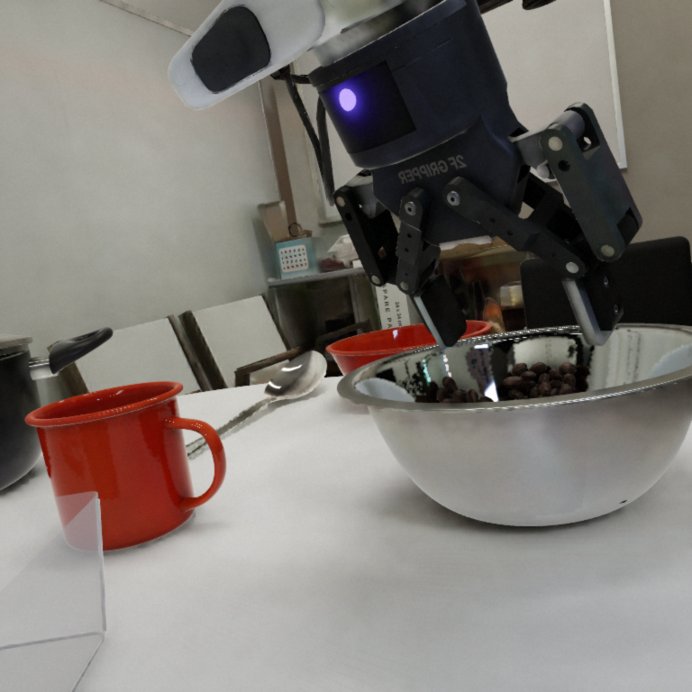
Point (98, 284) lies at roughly 1.981 m from the camera.
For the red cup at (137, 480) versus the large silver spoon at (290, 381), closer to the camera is the red cup.
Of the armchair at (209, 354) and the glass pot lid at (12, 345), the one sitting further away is the armchair.
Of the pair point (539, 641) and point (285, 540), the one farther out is point (285, 540).
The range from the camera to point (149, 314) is 2.174 m.
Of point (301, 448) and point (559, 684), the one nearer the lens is point (559, 684).
